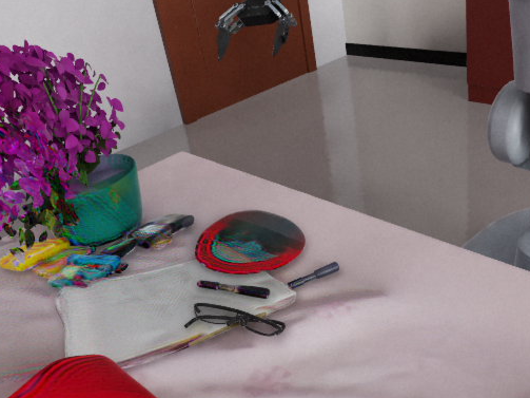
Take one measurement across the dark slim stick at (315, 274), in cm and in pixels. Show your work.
Actual span ≈ 7.6 cm
Opposite edges: (288, 286), (338, 265)
Apparent span = sqrt((338 - 288)^2 + (286 - 265)^2) = 54 px
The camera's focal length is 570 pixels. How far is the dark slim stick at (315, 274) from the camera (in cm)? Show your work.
Distance from the camera = focal length * actual span / apparent span = 570 * 7.6 / 54 = 80.2 cm
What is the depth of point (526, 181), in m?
1.966
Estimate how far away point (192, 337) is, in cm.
71.7
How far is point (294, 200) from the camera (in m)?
1.017
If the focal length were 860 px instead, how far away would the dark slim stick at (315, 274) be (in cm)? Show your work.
Distance from the camera = focal length * actual span / apparent span = 860 * 7.6 / 54 = 121.0 cm
